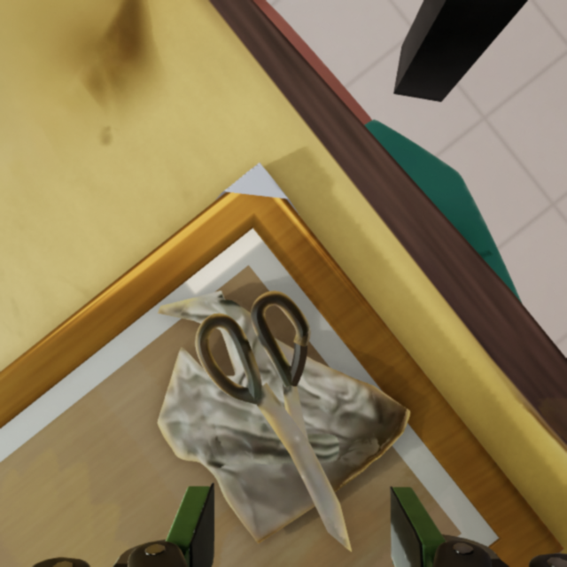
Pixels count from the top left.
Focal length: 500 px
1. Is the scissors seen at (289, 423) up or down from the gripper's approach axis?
Down
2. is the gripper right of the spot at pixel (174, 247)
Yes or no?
Yes
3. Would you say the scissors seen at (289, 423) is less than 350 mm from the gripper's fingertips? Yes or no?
Yes
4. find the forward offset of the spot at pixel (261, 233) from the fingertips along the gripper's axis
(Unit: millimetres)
About 200 mm
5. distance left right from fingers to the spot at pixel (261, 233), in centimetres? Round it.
2 cm left
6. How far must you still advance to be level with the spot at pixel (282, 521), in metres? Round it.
About 0.20 m
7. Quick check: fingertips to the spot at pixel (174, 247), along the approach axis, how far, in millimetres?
About 196 mm
